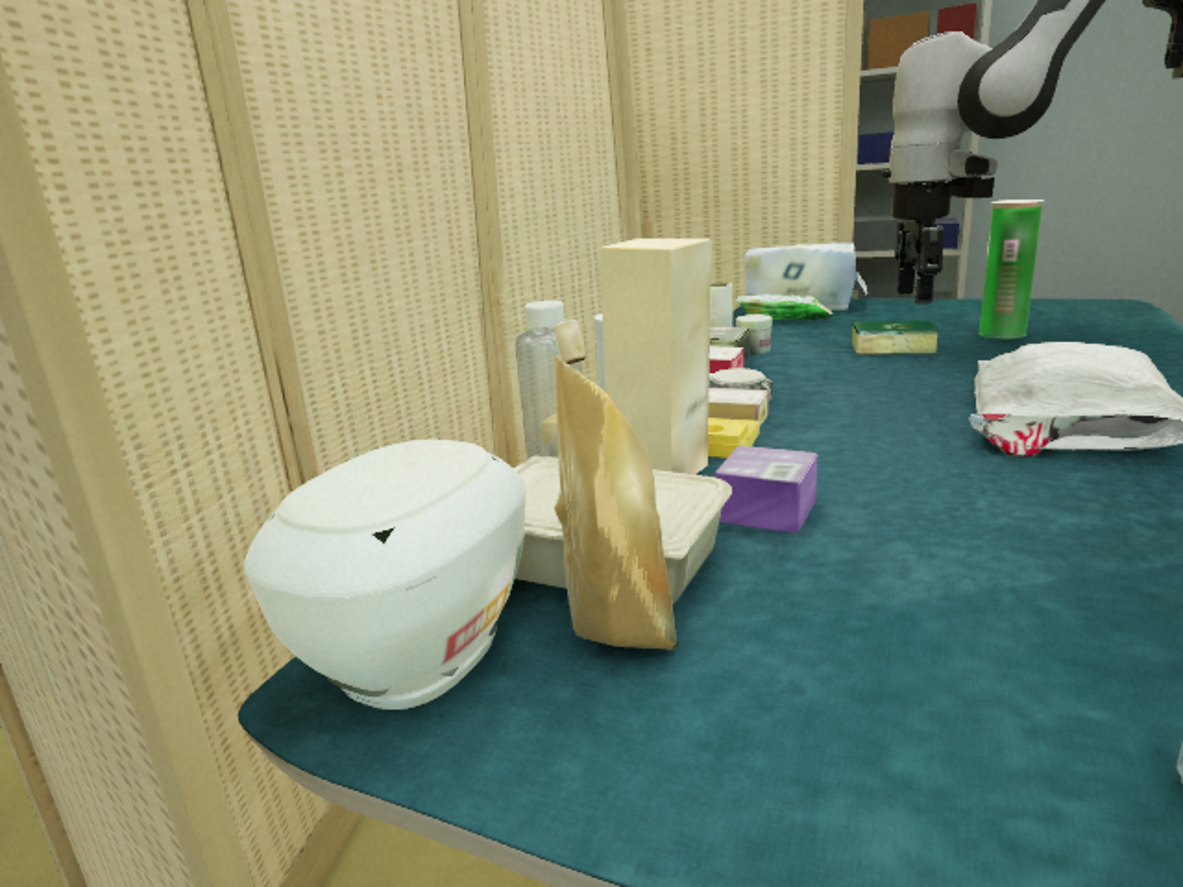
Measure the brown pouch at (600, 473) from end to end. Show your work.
Actual size ≈ 16.1 cm
Opposite edges: (587, 379), (626, 646)
Apparent size = √((626 - 587)² + (646 - 379)²) = 270 px
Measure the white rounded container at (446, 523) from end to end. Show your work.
Actual size ≈ 15.5 cm
Opposite edges: (314, 668), (482, 447)
Apparent size = √((482 - 314)² + (668 - 447)²) = 278 px
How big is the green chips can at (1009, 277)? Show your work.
Actual size ≈ 18.5 cm
Opposite edges: (1003, 338), (1016, 209)
Apparent size = √((1016 - 1003)² + (338 - 209)²) = 130 px
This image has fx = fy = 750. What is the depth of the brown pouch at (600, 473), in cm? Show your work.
Distance = focal length × actual size / apparent size = 750 × 16.1 / 270 = 44.7 cm
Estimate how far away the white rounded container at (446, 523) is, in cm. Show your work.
Distance = focal length × actual size / apparent size = 750 × 15.5 / 278 = 41.8 cm
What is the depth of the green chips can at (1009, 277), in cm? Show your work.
Distance = focal length × actual size / apparent size = 750 × 18.5 / 130 = 106.7 cm
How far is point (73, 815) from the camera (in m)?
0.651
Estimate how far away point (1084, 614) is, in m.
0.473
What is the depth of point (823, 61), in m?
1.544
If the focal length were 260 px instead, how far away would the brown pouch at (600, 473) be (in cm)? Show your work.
Distance = focal length × actual size / apparent size = 260 × 16.1 / 270 = 15.5 cm
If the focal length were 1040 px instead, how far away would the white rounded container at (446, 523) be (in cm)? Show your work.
Distance = focal length × actual size / apparent size = 1040 × 15.5 / 278 = 58.0 cm
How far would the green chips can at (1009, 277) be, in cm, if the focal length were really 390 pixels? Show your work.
Distance = focal length × actual size / apparent size = 390 × 18.5 / 130 = 55.5 cm
